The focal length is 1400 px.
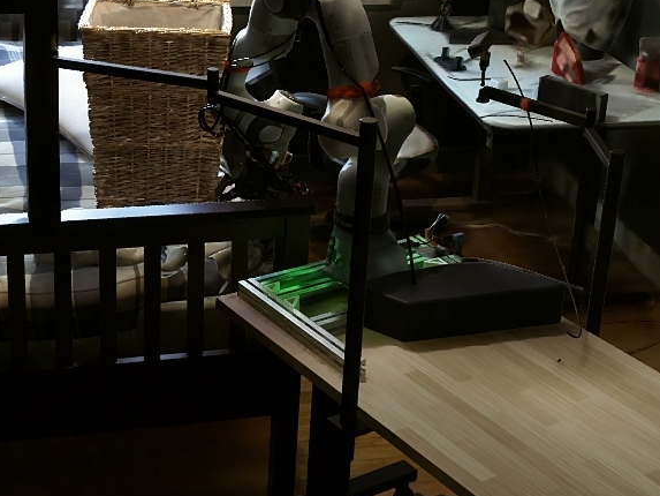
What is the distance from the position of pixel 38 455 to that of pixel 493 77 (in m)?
1.937

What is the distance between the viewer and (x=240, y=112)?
3242 millimetres

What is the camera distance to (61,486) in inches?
144.27

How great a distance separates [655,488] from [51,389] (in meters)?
1.402

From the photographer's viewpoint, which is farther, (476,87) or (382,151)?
(476,87)

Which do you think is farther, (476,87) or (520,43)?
(520,43)

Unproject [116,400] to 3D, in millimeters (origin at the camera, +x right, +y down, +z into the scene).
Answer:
(-494, 353, 3251)

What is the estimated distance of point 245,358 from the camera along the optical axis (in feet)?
10.817

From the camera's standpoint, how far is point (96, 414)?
325.1cm

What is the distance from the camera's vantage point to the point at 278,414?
3.377 m

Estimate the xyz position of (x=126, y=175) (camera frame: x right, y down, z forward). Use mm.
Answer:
(-525, -185, 3585)

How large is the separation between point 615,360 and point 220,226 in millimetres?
914

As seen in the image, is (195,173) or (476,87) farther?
(476,87)

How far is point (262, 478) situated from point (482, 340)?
1.023m

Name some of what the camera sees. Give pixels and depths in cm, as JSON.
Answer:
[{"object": "red wedge", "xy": [569, 51], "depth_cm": 459.0}, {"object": "crumpled bag", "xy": [528, 14], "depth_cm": 496.1}]

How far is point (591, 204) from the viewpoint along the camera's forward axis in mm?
4562

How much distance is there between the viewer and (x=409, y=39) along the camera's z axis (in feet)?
16.362

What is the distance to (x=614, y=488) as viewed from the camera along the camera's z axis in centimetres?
248.7
